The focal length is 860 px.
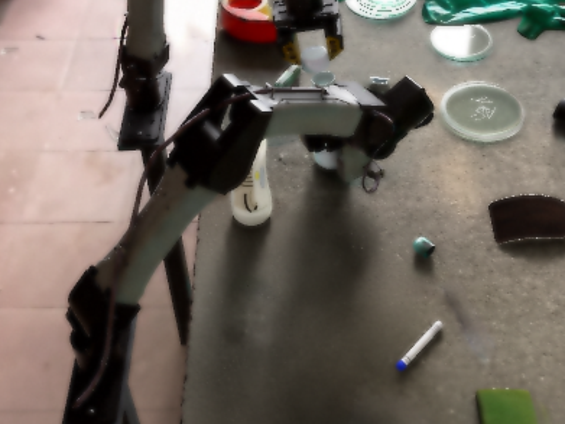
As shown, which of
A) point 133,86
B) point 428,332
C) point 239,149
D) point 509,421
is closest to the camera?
point 239,149

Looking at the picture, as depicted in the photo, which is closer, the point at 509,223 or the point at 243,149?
the point at 243,149

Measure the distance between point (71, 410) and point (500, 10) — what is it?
1.131m

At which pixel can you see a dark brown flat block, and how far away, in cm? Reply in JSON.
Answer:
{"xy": [515, 212], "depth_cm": 138.5}

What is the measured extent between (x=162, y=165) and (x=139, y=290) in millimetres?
593

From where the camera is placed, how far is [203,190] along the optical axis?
3.564 ft

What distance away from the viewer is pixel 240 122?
1049mm

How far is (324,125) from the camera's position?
116.2 cm

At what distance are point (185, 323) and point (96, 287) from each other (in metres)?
0.978

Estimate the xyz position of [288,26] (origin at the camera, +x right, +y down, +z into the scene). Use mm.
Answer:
(9, -284, 1310)

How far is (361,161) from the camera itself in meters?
1.390

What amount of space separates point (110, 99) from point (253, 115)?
505 mm

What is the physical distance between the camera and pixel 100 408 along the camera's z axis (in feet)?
3.846

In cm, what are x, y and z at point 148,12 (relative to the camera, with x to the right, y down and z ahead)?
(-22.2, -33.0, 140.2)

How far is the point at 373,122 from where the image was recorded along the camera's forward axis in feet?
3.939

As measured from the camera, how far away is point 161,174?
5.622 ft

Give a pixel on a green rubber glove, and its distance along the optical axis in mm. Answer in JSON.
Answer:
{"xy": [484, 2], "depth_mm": 1762}

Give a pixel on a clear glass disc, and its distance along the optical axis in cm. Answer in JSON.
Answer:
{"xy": [458, 36], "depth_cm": 171.5}

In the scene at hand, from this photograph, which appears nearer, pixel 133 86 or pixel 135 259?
pixel 135 259

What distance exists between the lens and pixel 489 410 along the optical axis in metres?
1.145
